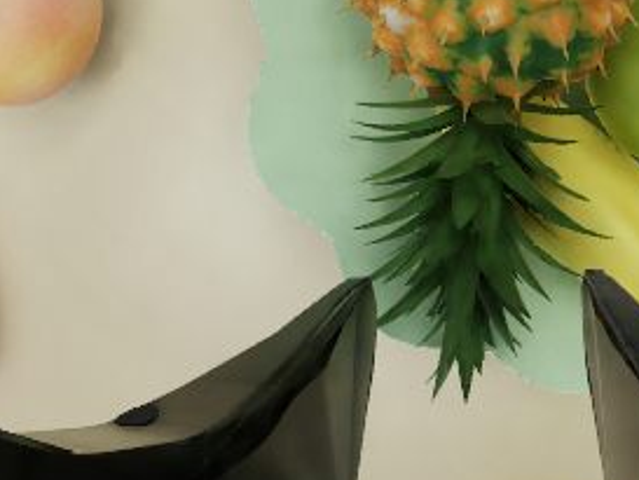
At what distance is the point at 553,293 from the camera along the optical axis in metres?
0.250

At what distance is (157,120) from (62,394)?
6.77 inches

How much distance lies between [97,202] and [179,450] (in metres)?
0.282

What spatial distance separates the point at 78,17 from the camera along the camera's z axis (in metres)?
0.260

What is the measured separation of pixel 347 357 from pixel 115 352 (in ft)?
0.840

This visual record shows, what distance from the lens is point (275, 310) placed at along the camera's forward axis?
323mm

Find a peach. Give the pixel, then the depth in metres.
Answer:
(31, 1), 0.243 metres

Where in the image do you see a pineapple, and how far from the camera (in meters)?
[466, 1], 0.171 meters

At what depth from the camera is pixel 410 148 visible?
0.259 m

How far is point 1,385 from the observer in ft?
1.268

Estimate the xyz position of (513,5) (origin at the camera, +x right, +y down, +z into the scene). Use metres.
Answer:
(0.049, -0.063, 0.169)

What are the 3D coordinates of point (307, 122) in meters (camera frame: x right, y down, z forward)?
(-0.005, -0.041, 0.243)

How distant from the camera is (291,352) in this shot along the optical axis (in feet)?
0.341

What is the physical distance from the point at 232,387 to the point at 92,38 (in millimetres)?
229

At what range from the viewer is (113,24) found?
30.3 centimetres

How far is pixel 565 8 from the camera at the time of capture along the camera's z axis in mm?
170
